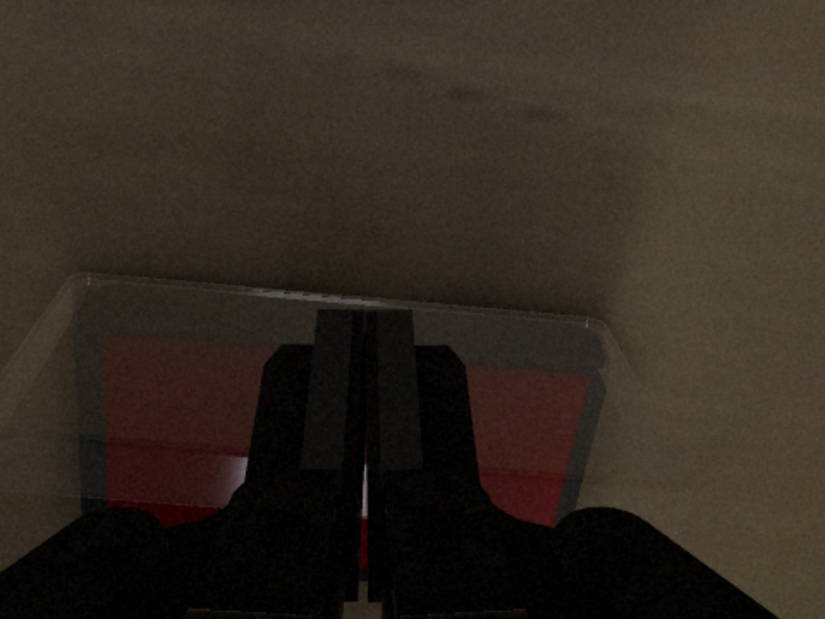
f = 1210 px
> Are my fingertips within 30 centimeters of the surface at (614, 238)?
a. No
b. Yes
b.
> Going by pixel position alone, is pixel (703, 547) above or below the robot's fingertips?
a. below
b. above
a.
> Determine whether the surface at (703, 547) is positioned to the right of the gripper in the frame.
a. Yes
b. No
a.
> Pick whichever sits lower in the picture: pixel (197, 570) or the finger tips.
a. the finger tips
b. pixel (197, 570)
b.
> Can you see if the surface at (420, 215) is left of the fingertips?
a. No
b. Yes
a.
